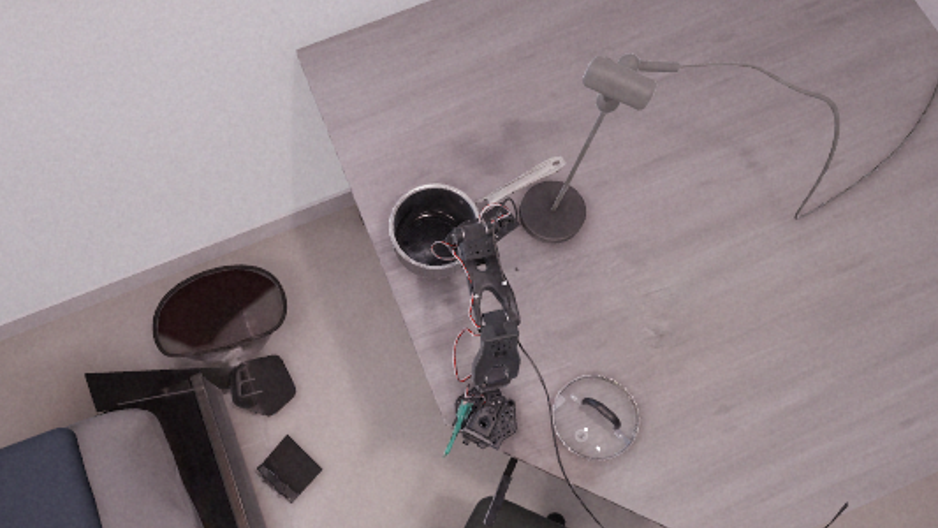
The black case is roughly 0.14 m across.
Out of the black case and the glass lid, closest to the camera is the glass lid.
